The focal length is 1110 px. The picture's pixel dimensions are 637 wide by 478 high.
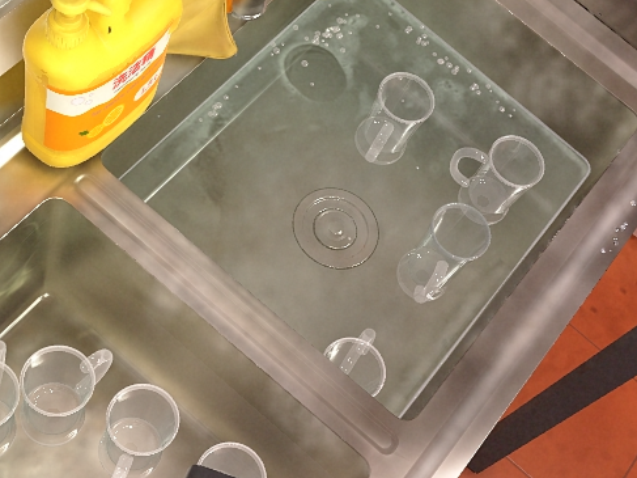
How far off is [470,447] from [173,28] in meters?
0.493

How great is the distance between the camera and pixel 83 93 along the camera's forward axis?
38.41 inches

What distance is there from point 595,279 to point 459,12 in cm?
39.9

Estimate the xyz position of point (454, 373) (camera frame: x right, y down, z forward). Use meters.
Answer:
(0.137, 0.136, 1.119)

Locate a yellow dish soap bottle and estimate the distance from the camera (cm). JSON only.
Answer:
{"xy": [101, 30], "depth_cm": 96.0}

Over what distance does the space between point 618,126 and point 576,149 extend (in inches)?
3.31

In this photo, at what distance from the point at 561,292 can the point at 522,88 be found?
0.339 m

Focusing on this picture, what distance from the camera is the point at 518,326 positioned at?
1.160m

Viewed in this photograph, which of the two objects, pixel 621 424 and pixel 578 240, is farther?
pixel 621 424

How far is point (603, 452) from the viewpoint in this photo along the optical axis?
2.038 m

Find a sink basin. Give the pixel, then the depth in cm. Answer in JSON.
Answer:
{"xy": [612, 126], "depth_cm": 136.1}

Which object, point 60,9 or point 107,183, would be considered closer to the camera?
point 60,9

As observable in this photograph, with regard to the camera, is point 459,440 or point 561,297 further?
point 561,297

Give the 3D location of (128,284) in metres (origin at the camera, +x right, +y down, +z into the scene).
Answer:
(-0.194, 0.047, 1.138)

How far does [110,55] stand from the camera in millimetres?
971

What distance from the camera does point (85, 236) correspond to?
44.20 inches

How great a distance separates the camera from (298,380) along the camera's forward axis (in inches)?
42.33

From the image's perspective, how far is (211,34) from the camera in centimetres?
118.9

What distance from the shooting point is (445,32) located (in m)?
1.432
